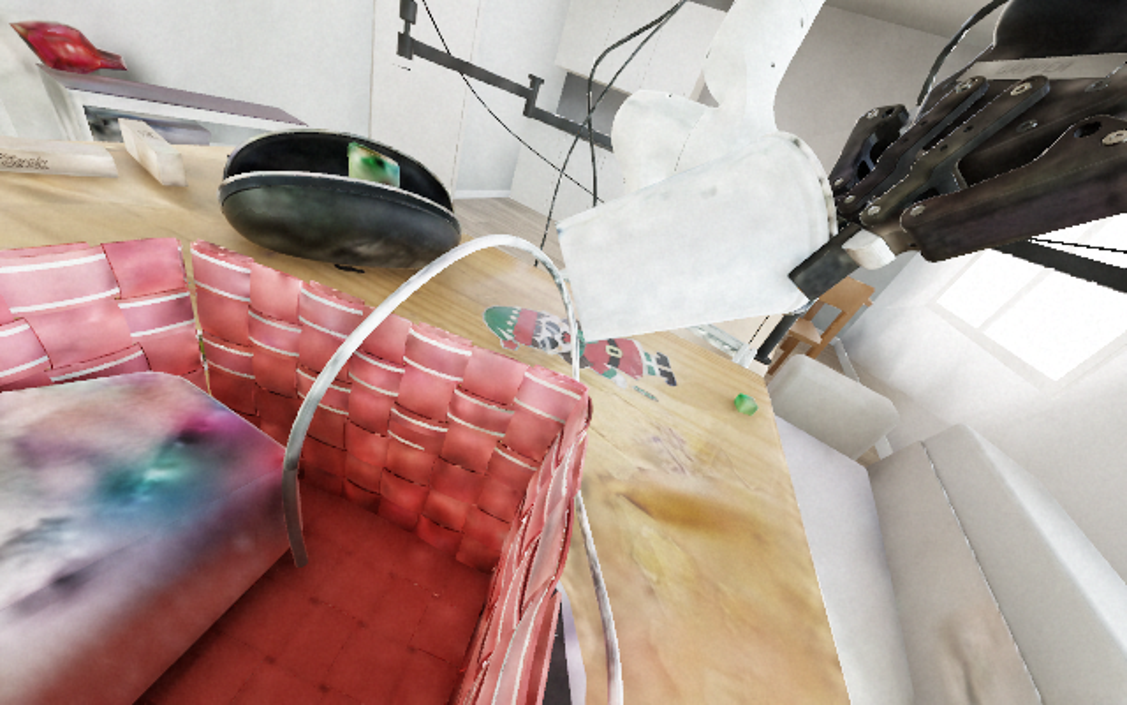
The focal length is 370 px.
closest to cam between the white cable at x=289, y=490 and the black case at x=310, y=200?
white cable
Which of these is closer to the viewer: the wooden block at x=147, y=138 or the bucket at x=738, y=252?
bucket
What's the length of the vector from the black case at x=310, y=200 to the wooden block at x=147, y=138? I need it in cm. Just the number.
18.0
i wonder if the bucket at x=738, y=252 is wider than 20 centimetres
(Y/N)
N
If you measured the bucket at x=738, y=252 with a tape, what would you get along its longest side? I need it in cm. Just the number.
14.1
